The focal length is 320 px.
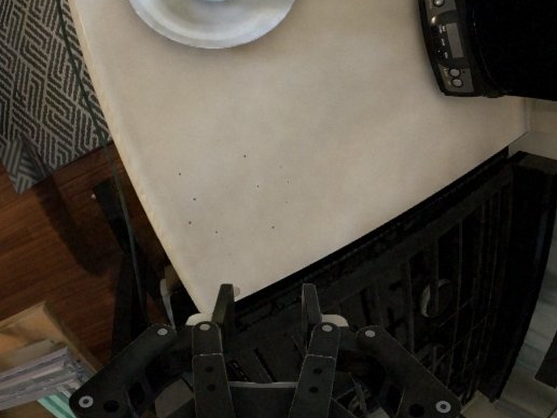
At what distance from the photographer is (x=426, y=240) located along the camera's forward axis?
34.5 centimetres

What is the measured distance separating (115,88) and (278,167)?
0.16m

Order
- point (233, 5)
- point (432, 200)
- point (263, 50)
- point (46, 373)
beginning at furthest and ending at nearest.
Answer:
point (432, 200) → point (46, 373) → point (263, 50) → point (233, 5)

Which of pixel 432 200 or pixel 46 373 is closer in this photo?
pixel 46 373

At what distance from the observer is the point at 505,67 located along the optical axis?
12.28 inches

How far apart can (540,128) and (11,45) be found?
153.1cm

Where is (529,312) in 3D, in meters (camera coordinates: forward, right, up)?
(0.487, 0.521, -0.224)

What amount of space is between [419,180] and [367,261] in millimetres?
127

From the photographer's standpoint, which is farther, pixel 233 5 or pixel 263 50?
pixel 263 50

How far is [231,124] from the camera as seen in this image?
0.844ft

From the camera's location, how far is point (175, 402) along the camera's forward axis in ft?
3.62

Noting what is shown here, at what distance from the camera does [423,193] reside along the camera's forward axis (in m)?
0.37

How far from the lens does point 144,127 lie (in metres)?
0.23

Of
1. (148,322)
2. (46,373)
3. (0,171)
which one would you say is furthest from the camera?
(0,171)

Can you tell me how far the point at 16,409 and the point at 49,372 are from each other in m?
0.19

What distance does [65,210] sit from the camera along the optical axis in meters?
1.00

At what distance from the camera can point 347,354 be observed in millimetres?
124

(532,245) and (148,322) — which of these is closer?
(532,245)

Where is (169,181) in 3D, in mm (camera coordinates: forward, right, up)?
(252, -91, 22)

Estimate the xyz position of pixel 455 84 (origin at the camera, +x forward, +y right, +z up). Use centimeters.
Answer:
(30.8, 20.7, 14.3)

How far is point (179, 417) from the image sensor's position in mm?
85

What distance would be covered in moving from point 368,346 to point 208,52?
0.23m

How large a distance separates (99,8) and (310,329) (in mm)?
268
